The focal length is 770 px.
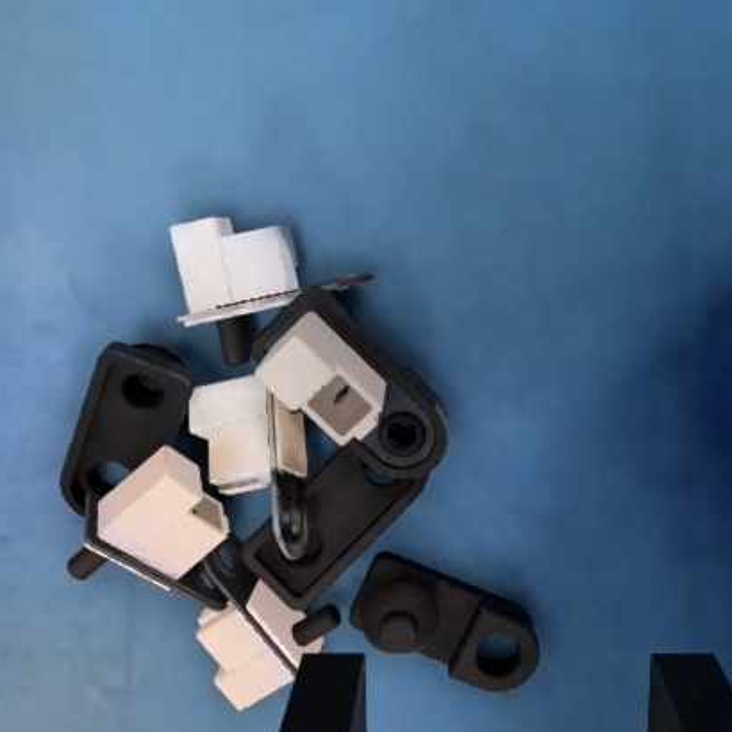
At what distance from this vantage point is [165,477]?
0.17 meters

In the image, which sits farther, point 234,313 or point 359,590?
point 359,590

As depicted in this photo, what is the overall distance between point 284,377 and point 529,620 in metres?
0.10

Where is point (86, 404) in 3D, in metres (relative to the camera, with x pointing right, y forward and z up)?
(-0.059, 0.173, -0.007)

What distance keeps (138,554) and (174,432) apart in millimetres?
26

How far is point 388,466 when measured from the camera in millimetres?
168

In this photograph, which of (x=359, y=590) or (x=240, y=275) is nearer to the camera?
(x=240, y=275)

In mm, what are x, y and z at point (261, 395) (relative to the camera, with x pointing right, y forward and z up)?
(-22, 172, -6)

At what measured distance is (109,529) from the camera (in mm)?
170

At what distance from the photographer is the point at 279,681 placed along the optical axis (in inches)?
7.58

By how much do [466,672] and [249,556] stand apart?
6.1cm

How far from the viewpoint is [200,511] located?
187 millimetres

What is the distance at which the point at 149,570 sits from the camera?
0.579 ft

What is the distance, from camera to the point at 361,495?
0.597 feet

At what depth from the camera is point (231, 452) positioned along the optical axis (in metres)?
0.17

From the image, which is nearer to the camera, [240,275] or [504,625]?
[240,275]

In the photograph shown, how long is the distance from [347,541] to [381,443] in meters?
0.03
